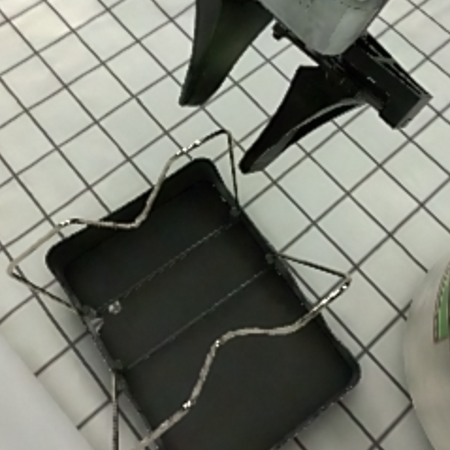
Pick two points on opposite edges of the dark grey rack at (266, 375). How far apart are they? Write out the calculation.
True size ≈ 20.4 cm
Opposite edges: (105, 215), (291, 438)
Apparent size = √((291 - 105)² + (438 - 215)²) = 290 px
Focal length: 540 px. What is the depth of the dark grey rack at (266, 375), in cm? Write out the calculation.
Distance = focal length × true size / apparent size = 540 × 20.4 / 290 = 38.0 cm
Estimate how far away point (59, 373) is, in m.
0.379
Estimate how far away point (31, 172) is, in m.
0.445
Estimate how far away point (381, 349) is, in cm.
39.8
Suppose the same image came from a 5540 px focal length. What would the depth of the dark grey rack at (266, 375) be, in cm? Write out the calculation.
Distance = focal length × true size / apparent size = 5540 × 20.4 / 290 = 389.7 cm
